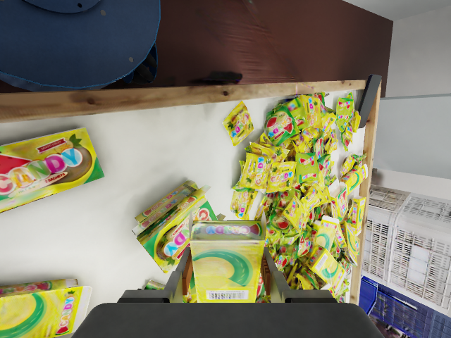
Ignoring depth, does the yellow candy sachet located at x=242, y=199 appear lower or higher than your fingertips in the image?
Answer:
The yellow candy sachet located at x=242, y=199 is higher in the image.
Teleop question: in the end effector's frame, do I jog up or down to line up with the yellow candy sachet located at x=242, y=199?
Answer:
Move down.
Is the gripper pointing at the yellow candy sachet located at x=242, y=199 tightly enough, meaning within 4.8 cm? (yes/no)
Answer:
Yes.
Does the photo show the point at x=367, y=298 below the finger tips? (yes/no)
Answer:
Yes.
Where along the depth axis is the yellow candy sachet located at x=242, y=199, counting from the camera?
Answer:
Somewhere near 41.3 cm.
